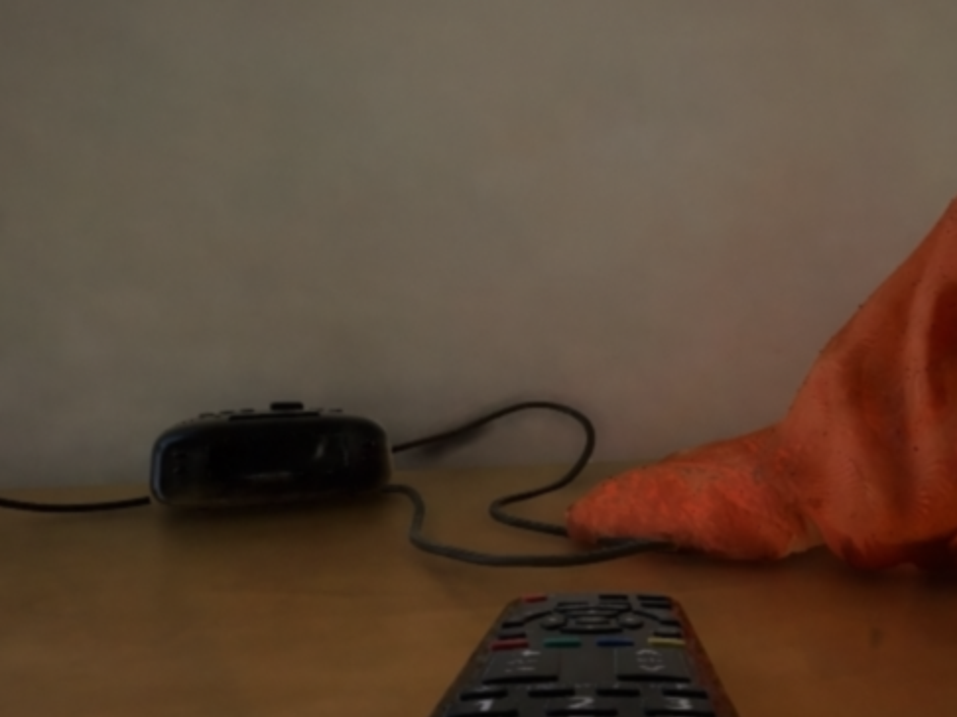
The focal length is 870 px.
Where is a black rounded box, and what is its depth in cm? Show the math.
Pixel: (262, 446)
Edges: (265, 409), (274, 502)
Size in the image = √((274 - 265)² + (502 - 409)²) = 93 px
Actual size ≈ 4.5 cm
Distance = focal length × actual size / size in the image = 870 × 4.5 / 93 = 42.1 cm
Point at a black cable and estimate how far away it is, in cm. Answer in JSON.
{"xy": [424, 544], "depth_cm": 32.9}
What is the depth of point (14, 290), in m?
0.45
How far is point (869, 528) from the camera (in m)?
0.31
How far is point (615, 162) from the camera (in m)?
0.51
